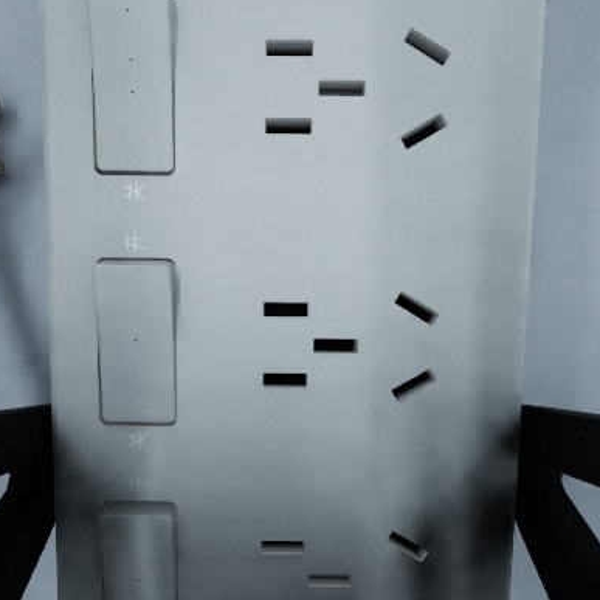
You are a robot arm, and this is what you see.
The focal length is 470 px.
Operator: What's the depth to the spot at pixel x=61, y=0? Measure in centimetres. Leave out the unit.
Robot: 8.7
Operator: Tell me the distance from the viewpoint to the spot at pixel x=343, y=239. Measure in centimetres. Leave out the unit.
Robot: 8.6
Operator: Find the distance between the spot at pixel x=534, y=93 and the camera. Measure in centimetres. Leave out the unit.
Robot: 8.8
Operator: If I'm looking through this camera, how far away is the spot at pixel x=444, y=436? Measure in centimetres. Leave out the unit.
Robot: 8.4
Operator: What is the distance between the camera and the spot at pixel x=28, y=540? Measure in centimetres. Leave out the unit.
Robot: 7.6
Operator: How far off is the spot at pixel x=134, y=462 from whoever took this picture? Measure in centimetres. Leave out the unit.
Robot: 8.3
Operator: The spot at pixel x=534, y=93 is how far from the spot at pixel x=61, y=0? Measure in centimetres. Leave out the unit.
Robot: 8.2
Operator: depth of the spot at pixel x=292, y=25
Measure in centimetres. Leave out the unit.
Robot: 8.7
